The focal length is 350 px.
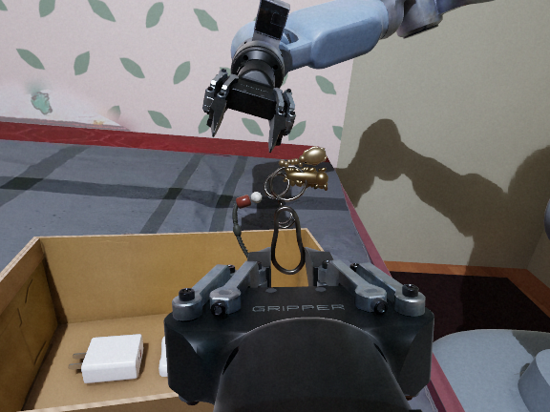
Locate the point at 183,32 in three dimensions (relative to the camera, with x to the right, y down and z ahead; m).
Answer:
(-0.288, -0.548, 1.100)

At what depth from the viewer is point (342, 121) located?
1.217 meters

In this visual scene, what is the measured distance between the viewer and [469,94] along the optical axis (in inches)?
46.78

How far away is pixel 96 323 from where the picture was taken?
41.0 centimetres

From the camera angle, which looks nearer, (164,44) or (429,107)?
(164,44)

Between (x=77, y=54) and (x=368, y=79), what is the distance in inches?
37.42

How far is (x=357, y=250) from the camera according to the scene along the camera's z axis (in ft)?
2.036

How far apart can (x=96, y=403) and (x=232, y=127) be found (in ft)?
3.598

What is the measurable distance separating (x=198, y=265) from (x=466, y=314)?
3.573ft

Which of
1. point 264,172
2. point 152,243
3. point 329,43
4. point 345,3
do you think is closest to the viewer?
point 152,243

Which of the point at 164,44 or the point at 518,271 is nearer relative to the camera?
the point at 164,44

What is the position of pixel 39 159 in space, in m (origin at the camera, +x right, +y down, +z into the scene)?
(-0.563, -0.111, 0.839)

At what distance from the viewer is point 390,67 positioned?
115.0cm

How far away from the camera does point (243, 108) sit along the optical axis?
39.3cm

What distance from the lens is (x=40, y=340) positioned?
14.10 inches

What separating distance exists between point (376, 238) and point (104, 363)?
123.0cm

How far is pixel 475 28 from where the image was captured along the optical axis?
3.623 feet
